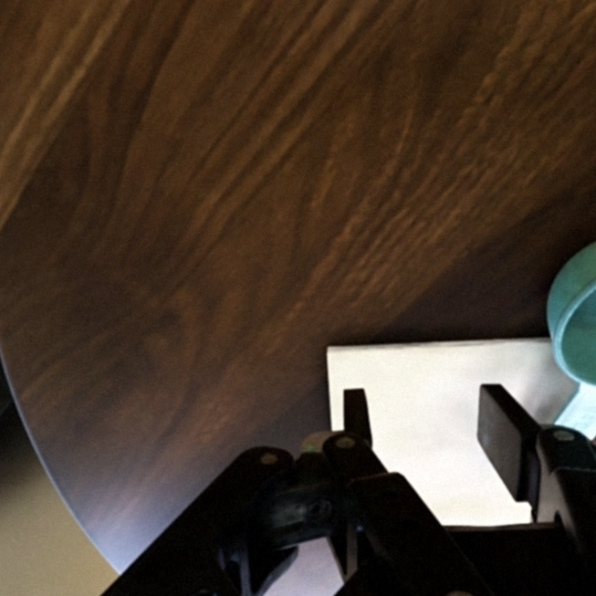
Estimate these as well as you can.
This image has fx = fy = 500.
| farther from viewpoint the spot at pixel [216, 447] vs the spot at pixel [57, 300] | The spot at pixel [216, 447]. |
| Distance (the spot at pixel [392, 109], the spot at pixel [230, 401]) | 0.145 metres. |
| the spot at pixel [230, 401] vs the spot at pixel [39, 475] farther | The spot at pixel [39, 475]. |
| Euclidean distance the spot at pixel [151, 363] to the spot at pixel [216, 447] | 0.057 metres. |
| the spot at pixel [349, 123] distance to camera | 0.174 metres. |
| viewer distance to the spot at pixel [151, 363] | 0.228 metres. |
| the spot at pixel [392, 109] depth (from camera) | 0.170 metres. |
